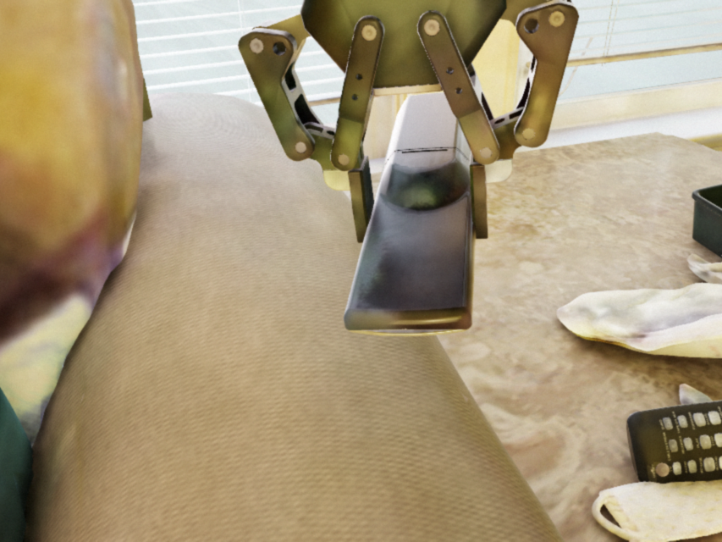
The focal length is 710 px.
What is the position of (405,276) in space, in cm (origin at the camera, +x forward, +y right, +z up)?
(29.6, 1.8, -0.2)

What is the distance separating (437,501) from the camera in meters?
0.292

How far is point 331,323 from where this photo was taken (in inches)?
14.74

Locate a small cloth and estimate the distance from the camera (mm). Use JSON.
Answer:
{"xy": [646, 506], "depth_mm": 443}

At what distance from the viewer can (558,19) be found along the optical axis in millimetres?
277

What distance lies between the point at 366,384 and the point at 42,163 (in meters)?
0.234

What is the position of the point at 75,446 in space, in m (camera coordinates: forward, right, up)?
(0.381, -0.151, -0.093)

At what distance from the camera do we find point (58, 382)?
0.436 metres

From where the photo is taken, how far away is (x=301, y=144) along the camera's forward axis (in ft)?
1.043

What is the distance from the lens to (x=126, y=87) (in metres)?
0.464

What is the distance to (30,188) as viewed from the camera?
416 millimetres

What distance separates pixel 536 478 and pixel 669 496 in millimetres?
83

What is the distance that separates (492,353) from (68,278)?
1.062ft

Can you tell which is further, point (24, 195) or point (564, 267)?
point (564, 267)

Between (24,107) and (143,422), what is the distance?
0.656 ft

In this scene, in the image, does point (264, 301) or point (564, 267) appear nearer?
point (264, 301)

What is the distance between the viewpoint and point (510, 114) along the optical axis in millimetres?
314

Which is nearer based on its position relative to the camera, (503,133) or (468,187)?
(503,133)
